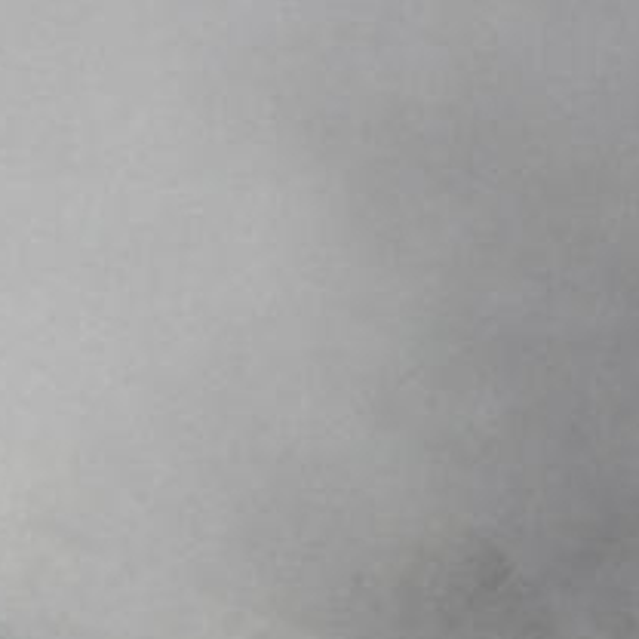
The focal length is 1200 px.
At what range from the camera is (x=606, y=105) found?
0.245 meters

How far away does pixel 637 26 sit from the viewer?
0.242m

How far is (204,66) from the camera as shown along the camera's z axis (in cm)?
26.9

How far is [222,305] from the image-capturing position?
26.9 centimetres

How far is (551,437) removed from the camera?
249mm

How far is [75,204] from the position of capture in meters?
0.279

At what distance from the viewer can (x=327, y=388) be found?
0.863ft

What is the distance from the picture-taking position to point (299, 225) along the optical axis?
10.39 inches

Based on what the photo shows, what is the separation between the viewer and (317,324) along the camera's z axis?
0.864 ft
